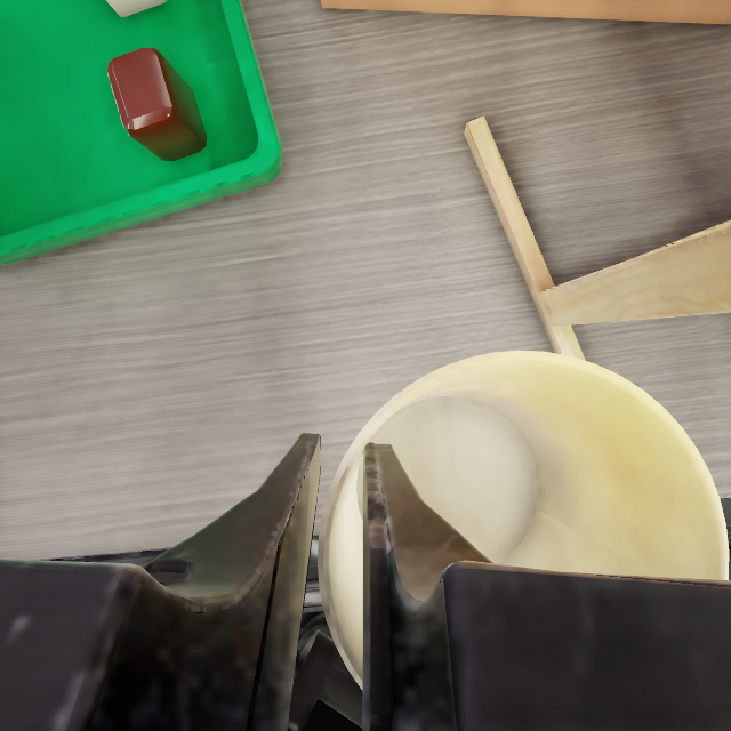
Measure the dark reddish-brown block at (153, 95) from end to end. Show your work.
Physical span ≈ 7.6 cm
Opposite edges: (138, 49), (175, 160)
Span in the image = sqrt((175 - 138)^2 + (160 - 49)^2) = 117 px
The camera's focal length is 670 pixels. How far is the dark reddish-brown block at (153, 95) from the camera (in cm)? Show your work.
Depth = focal length * physical span / span in the image = 670 * 7.6 / 117 = 43.5 cm
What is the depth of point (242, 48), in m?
0.418
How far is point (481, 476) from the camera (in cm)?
23.1
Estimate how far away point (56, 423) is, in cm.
49.9
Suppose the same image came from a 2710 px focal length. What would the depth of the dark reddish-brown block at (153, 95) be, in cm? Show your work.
Depth = focal length * physical span / span in the image = 2710 * 7.6 / 117 = 176.0 cm
